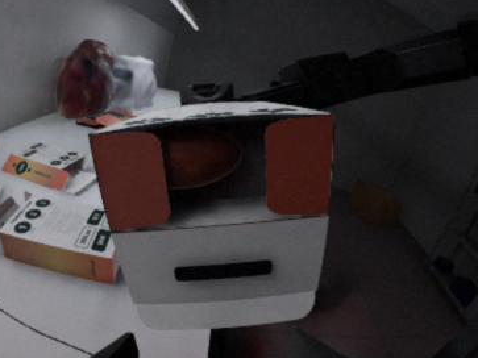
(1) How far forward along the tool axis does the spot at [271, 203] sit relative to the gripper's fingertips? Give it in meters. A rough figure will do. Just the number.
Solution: 0.04
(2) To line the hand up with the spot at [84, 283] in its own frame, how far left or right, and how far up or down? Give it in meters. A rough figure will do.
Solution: left 0.18 / down 0.12
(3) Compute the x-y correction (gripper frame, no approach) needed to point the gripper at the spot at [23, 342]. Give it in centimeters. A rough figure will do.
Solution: left 23 / down 14
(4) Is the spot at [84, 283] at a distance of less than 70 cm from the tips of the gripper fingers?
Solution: Yes
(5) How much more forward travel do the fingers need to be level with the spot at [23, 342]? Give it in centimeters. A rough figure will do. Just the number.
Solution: 10
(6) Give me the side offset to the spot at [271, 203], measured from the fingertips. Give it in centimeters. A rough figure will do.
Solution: right 3
